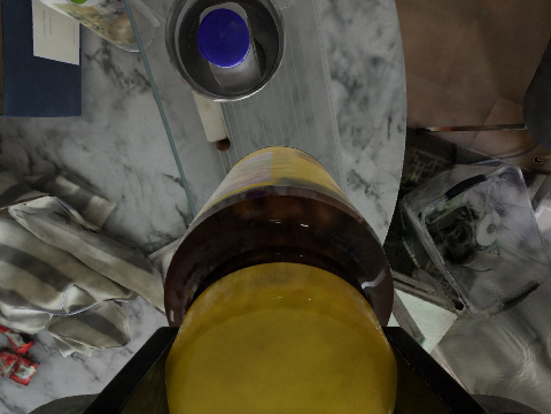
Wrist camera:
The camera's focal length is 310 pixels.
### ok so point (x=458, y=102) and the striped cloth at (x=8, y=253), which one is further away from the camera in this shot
As for point (x=458, y=102) and the striped cloth at (x=8, y=253), the farther away is point (x=458, y=102).

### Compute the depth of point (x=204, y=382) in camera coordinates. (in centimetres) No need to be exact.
From where the picture was taken, point (x=204, y=382) is about 7 cm away.

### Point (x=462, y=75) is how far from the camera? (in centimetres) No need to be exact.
The camera sees point (x=462, y=75) at a depth of 107 cm.

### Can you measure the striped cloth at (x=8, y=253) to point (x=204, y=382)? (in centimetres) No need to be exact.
distance from the striped cloth at (x=8, y=253) to point (x=204, y=382) is roughly 46 cm

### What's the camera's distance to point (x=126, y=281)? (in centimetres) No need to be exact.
Looking through the camera, point (x=126, y=281) is about 41 cm away.

